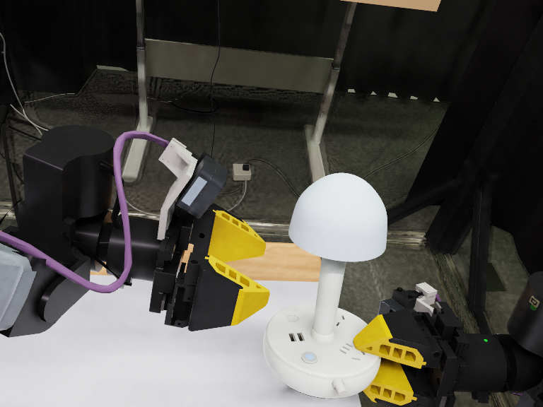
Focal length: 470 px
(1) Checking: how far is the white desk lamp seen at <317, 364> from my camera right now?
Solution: 44.2cm
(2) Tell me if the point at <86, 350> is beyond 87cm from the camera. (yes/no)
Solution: No
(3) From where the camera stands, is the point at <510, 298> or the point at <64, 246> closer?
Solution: The point at <64, 246>
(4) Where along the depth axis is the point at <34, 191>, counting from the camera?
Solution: 35.4cm
